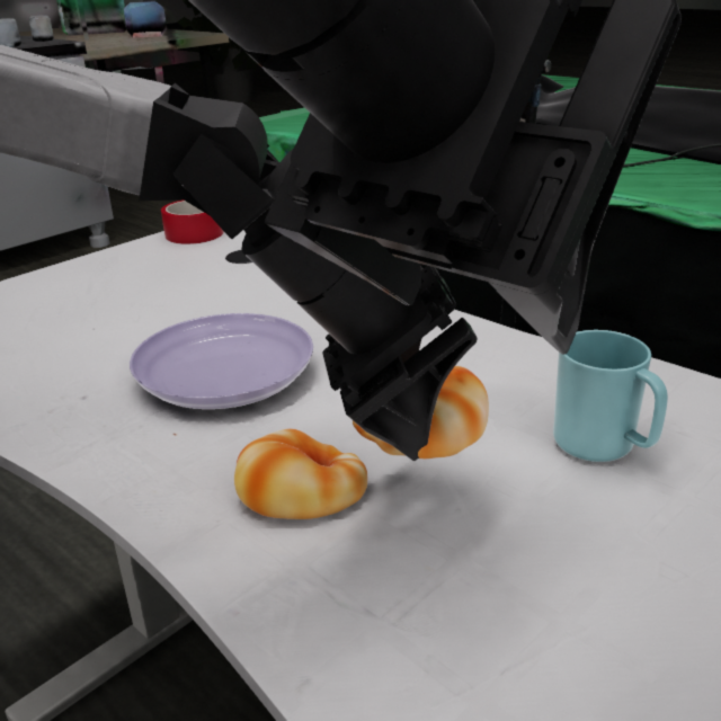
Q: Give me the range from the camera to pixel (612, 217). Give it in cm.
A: 105.0 cm.
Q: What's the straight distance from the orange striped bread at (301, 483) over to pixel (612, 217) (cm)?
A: 64.6 cm.
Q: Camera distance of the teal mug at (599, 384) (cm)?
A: 65.1 cm.
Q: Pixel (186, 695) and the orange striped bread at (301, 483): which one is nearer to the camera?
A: The orange striped bread at (301, 483).
